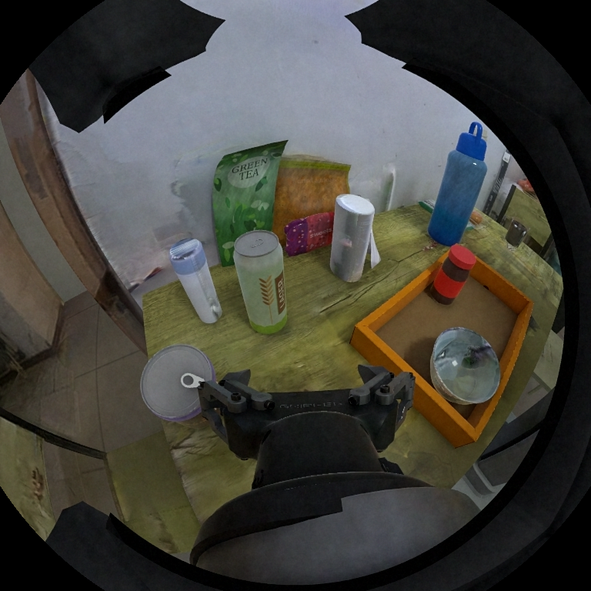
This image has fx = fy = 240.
planar end effector move to the green tea pouch located at (x=238, y=180) - left 11 cm, up 27 cm
the white roll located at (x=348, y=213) lateral side vs the fingertips - right
estimated depth of the green tea pouch located at (x=238, y=180) - 39 cm
